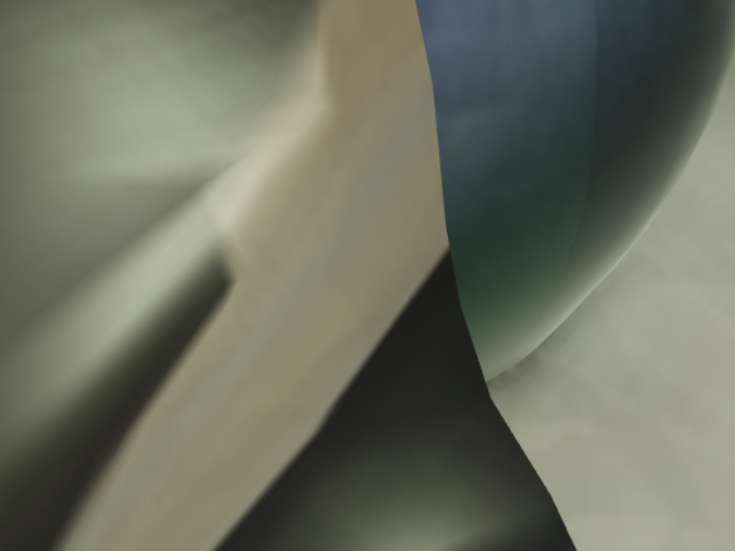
| deeper object, the point at column 97, row 395 vs the point at column 646, row 103 | the point at column 646, row 103 |
| deeper object, the point at column 721, row 44 vs the point at column 52, row 425 | the point at column 721, row 44 |
| deeper object, the point at column 495, row 152 vs the point at column 121, row 14 | the point at column 495, row 152 |
| the point at column 112, row 271 range from camera | 0.092 m |
